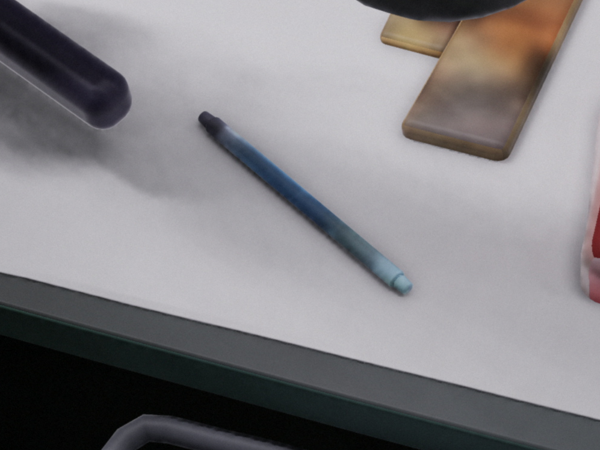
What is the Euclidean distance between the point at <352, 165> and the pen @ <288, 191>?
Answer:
I get 1.2 inches.
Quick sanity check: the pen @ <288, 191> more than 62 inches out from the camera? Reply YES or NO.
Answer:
NO
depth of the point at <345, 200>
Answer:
About 37.9 inches from the camera.
